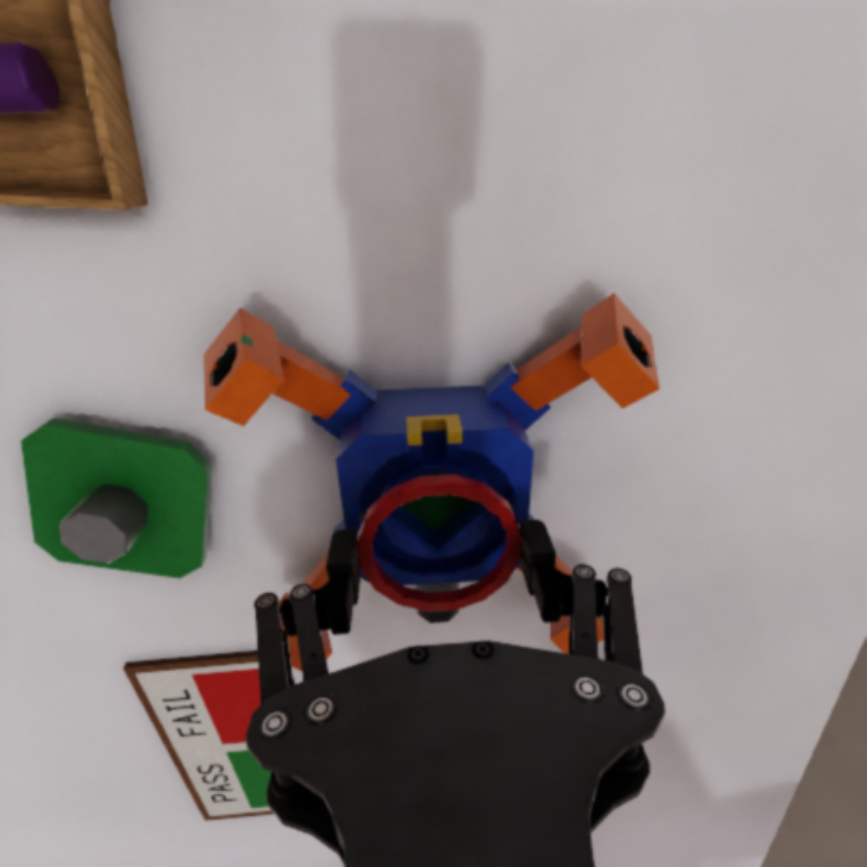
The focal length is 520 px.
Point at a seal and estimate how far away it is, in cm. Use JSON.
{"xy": [512, 525], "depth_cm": 17.3}
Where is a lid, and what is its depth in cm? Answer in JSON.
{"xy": [102, 507], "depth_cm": 20.0}
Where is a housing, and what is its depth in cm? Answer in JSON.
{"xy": [498, 458], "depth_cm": 18.3}
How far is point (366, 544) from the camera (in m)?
0.173
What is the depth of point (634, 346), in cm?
16.8
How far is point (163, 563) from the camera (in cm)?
23.2
